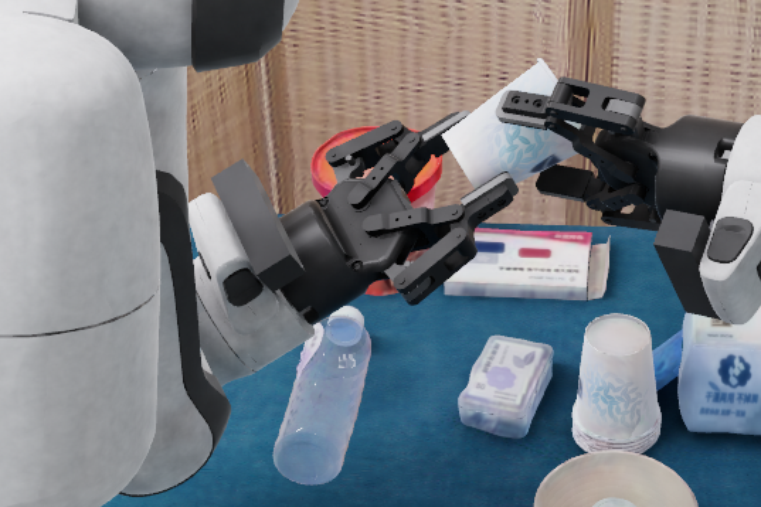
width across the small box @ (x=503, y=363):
0.06m.
